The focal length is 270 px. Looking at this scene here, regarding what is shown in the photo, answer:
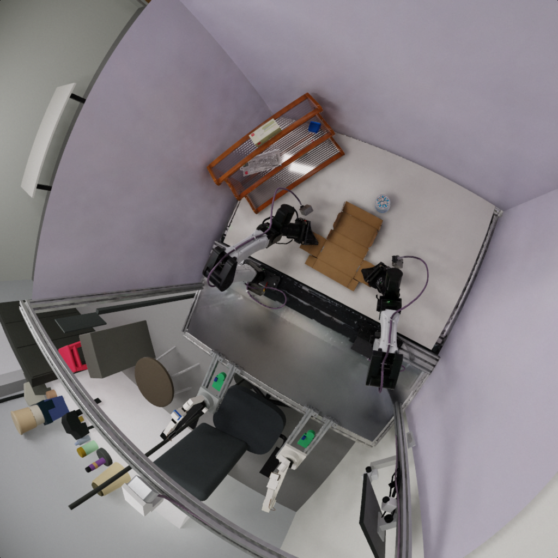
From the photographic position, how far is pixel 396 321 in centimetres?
80.1

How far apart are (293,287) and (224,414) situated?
1113 millimetres

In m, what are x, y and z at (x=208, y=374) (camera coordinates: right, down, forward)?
(-0.380, 0.516, 1.380)

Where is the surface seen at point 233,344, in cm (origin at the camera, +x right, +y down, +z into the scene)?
(-23.1, 33.1, 134.2)

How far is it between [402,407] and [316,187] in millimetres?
1094

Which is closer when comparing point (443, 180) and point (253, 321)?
point (443, 180)

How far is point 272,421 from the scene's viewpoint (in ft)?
5.192

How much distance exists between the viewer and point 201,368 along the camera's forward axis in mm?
2314

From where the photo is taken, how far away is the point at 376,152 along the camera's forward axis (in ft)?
3.481

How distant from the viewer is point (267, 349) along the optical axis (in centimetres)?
127.9

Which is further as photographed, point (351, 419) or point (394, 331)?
point (351, 419)

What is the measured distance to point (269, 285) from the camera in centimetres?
123.4

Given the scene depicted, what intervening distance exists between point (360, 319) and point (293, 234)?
0.461 meters

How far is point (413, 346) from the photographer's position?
1059 mm

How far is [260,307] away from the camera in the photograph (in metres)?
1.273

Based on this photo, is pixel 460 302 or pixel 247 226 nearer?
pixel 460 302

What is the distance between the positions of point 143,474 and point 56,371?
0.306m

